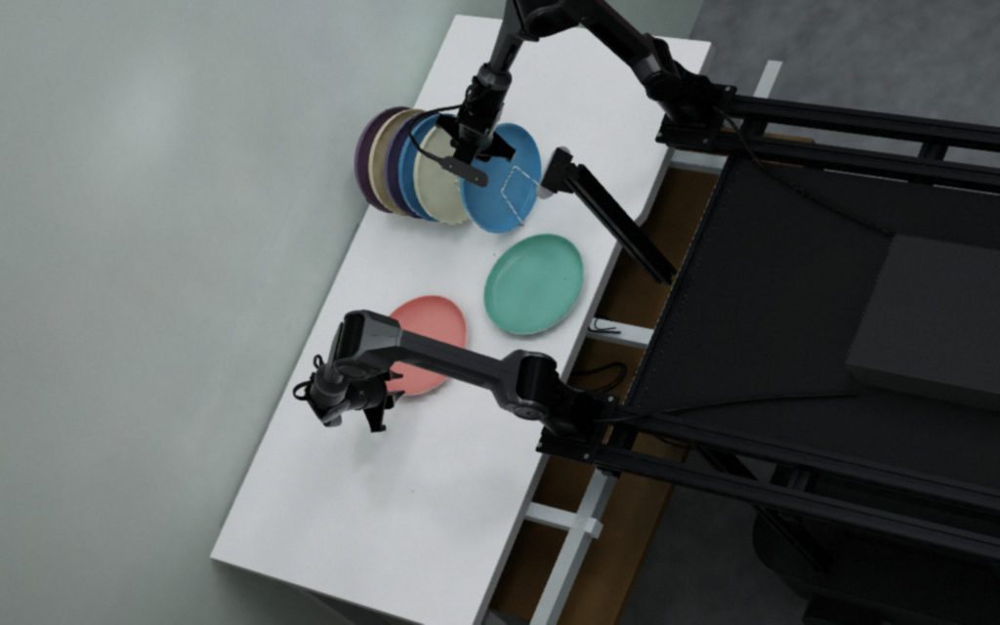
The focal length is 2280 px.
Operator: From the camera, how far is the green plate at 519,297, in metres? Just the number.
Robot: 4.04
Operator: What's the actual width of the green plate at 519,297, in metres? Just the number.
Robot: 0.20
